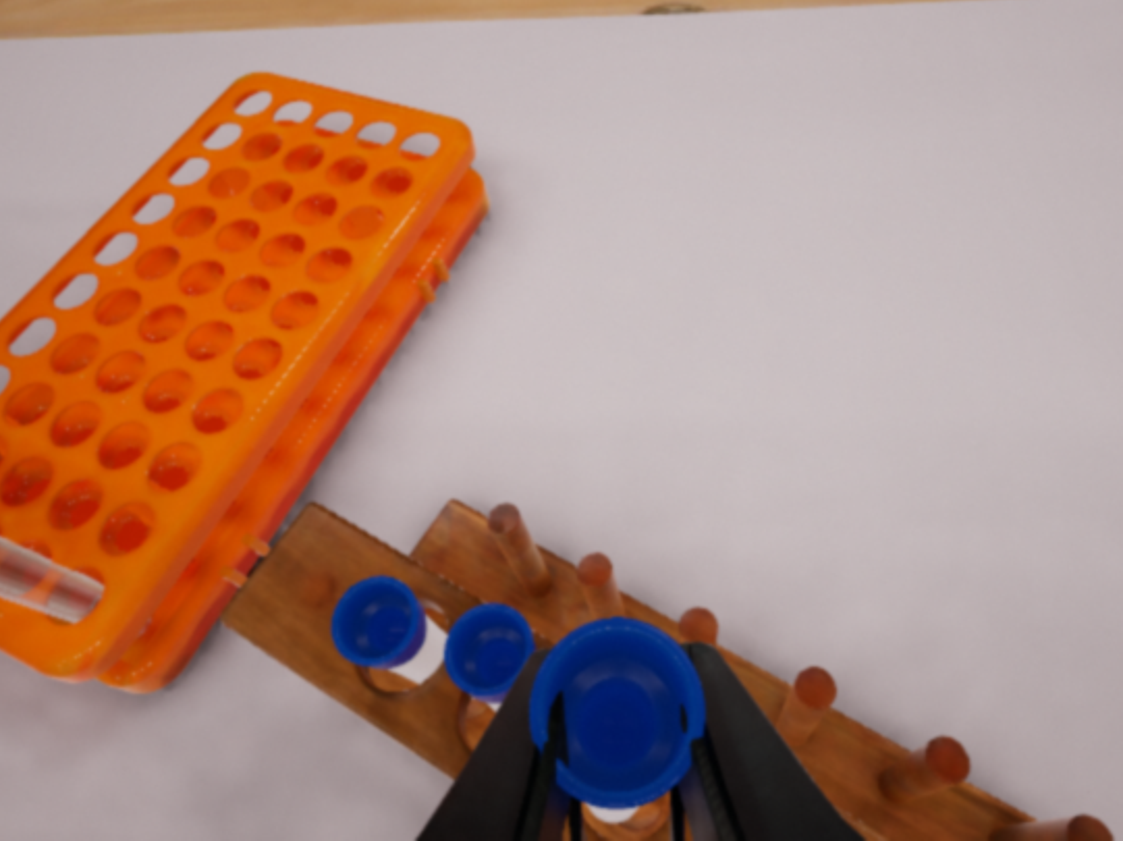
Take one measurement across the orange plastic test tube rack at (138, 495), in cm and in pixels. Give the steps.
Actual span ≈ 13.2 cm
Edges: (50, 268), (327, 451)
Span in pixels = √((327 − 50)² + (451 − 268)²) = 332 px
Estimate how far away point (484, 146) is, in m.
0.395
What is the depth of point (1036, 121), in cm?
37.4
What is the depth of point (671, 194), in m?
0.367
